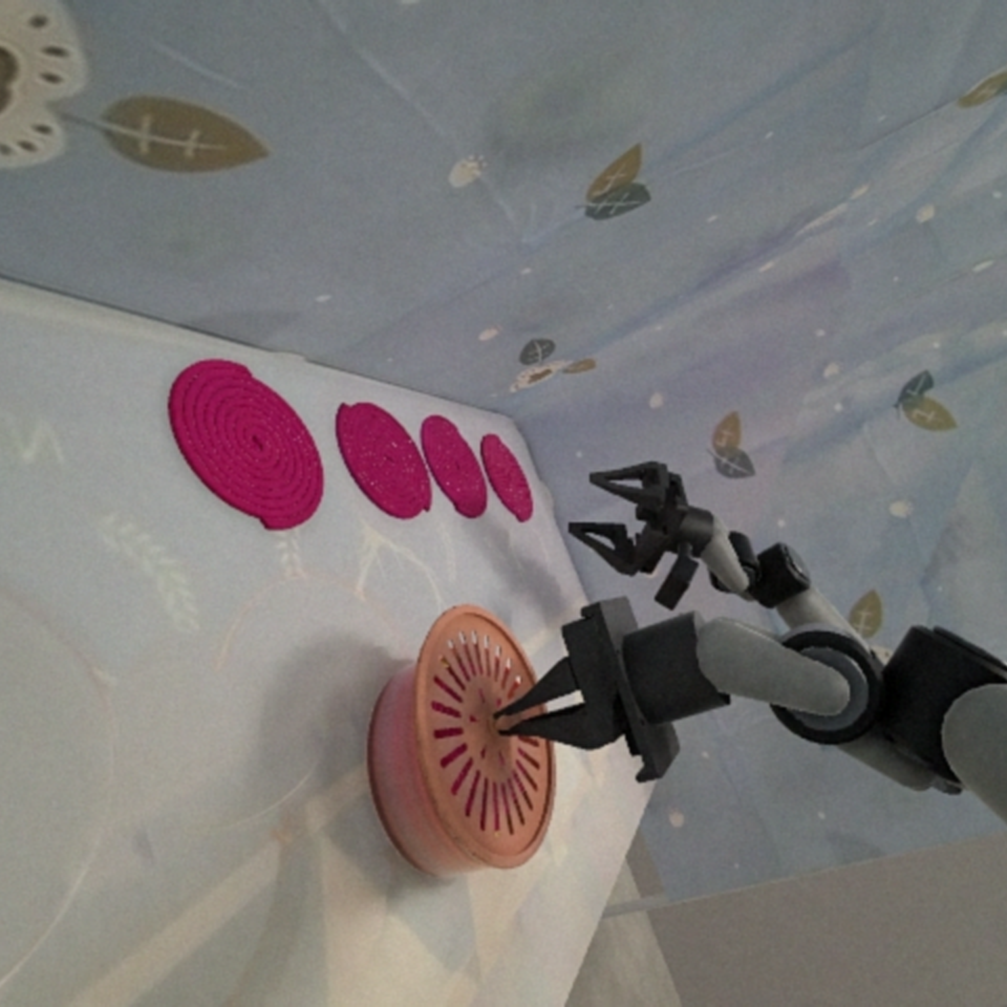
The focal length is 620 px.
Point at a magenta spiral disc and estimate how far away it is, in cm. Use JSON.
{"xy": [380, 439], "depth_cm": 58.9}
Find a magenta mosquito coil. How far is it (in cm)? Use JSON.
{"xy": [508, 475], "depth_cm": 84.6}
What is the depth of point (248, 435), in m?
0.434
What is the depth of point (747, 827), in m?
0.883
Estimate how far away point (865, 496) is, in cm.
82.8
